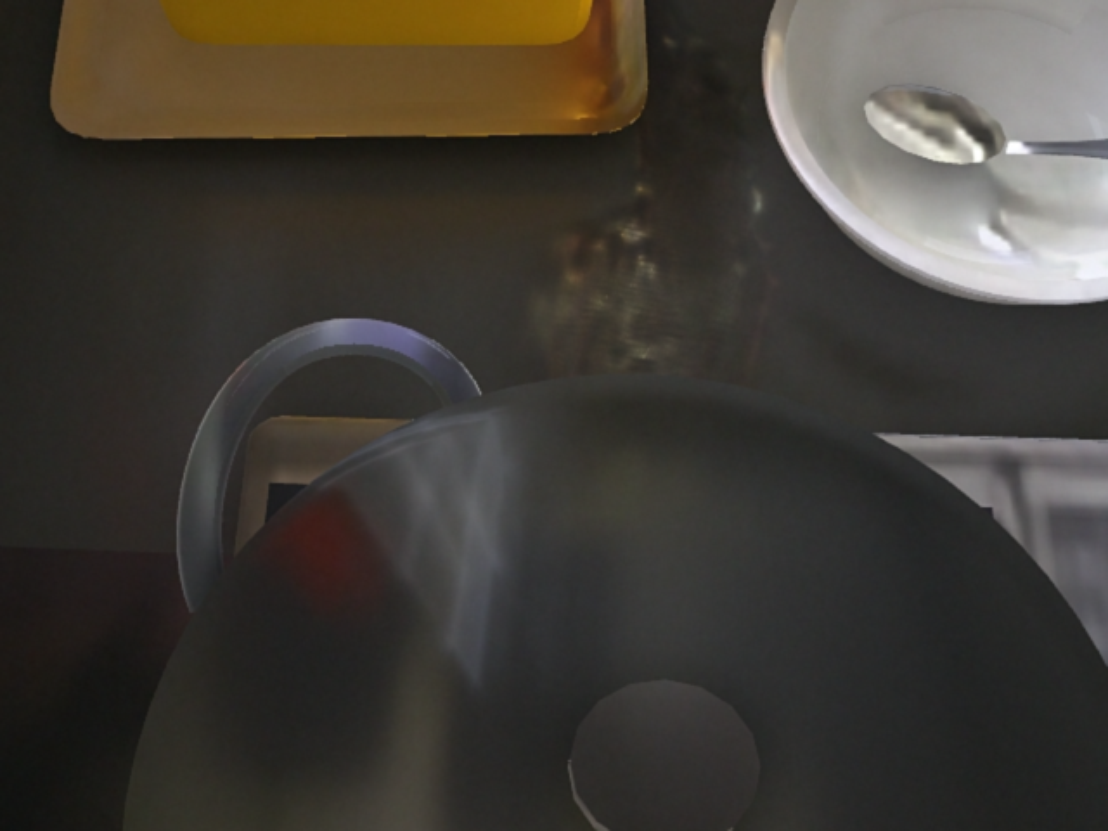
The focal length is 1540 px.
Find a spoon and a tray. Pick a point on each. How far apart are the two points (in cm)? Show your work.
Spoon: pixel (958, 128), depth ≈ 63.4 cm
Tray: pixel (187, 90), depth ≈ 64.3 cm
Gap in the image plane ≈ 31.9 cm
Depth gap = 64.3 - 63.4 = 0.9 cm
Distance = √(gap in the image plane² + depth gap²) = √(31.9² + 0.9²) = 31.9 cm
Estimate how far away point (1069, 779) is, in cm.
40.4
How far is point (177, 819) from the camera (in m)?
0.396
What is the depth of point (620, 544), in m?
0.414
